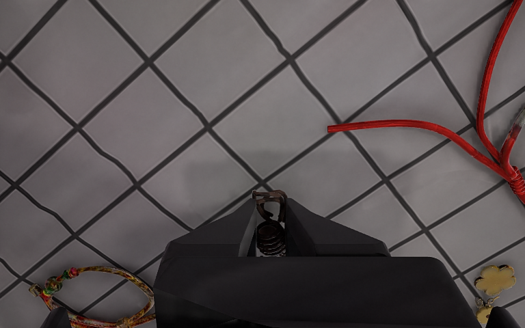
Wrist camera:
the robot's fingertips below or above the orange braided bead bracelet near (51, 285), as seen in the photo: above
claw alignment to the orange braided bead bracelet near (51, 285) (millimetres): 117 left; 56 down
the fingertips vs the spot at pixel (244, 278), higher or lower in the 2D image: higher
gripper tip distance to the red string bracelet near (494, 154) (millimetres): 106
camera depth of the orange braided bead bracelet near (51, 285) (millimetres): 216
